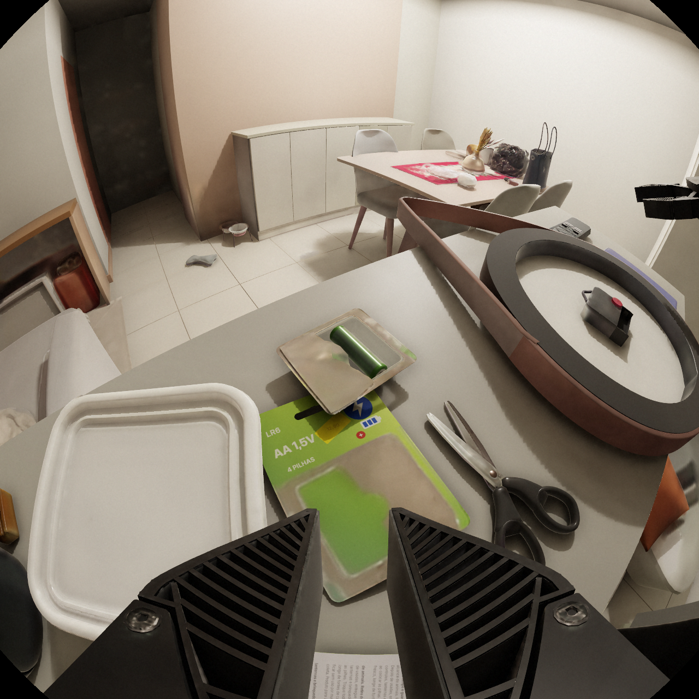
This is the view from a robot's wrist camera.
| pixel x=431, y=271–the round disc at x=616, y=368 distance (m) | 0.21 |
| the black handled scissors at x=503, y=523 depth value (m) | 0.14 |
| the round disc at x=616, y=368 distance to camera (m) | 0.21 |
